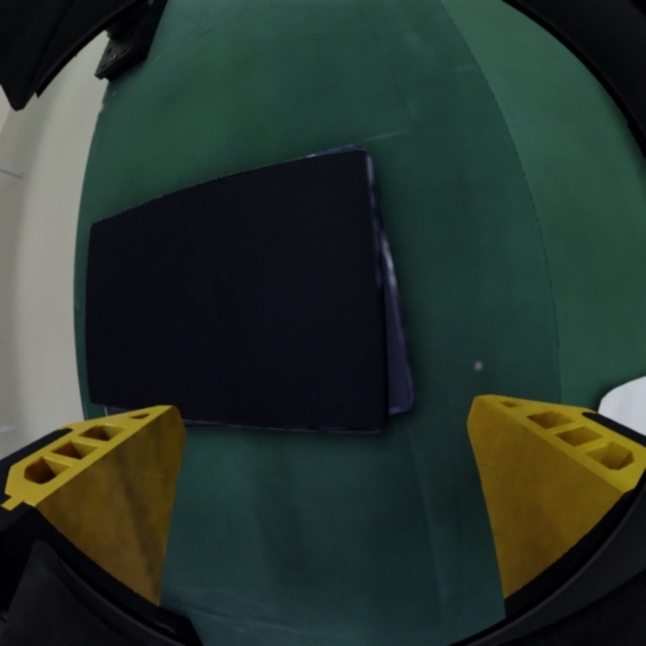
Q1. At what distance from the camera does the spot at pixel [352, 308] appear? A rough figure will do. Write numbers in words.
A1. six inches

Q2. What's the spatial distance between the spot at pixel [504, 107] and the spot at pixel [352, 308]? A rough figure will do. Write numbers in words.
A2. seven inches

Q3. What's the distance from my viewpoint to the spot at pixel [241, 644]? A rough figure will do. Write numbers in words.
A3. eight inches

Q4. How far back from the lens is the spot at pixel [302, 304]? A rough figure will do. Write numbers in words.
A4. seven inches

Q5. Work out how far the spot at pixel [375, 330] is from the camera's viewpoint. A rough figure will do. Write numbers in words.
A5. six inches

